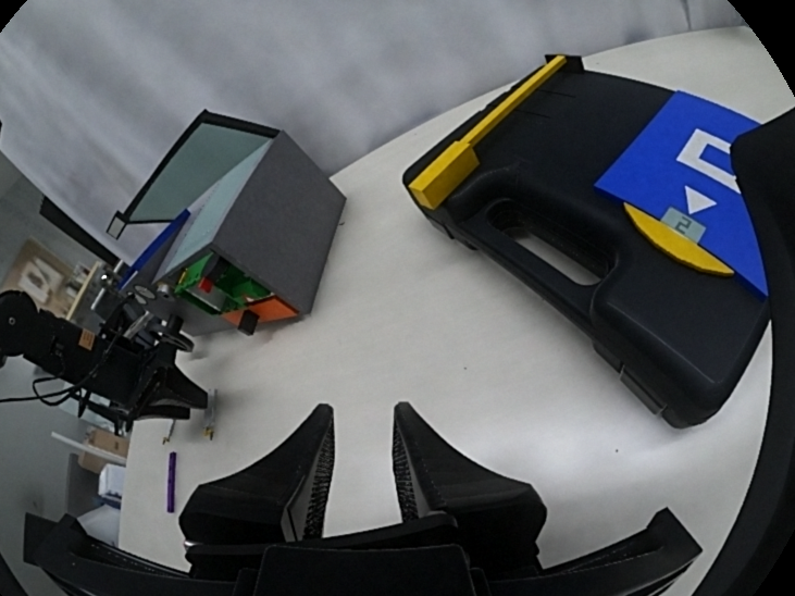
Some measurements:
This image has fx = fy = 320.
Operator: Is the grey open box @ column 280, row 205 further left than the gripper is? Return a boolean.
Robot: true
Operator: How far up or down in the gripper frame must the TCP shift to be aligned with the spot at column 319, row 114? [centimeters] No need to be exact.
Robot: 24 up
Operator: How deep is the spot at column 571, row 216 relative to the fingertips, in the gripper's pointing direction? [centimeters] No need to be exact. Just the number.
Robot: 5
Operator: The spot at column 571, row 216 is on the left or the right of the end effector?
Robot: right
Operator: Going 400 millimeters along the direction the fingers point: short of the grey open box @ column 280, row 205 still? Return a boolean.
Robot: false
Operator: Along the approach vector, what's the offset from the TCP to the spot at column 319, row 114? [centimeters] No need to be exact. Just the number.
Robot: 34
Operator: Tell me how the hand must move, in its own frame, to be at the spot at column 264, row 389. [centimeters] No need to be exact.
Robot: 10 left, 8 down, 18 forward
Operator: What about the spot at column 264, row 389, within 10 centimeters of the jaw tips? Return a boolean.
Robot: false
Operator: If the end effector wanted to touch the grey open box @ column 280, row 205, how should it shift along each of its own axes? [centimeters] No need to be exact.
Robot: 8 left, 10 up, 22 forward
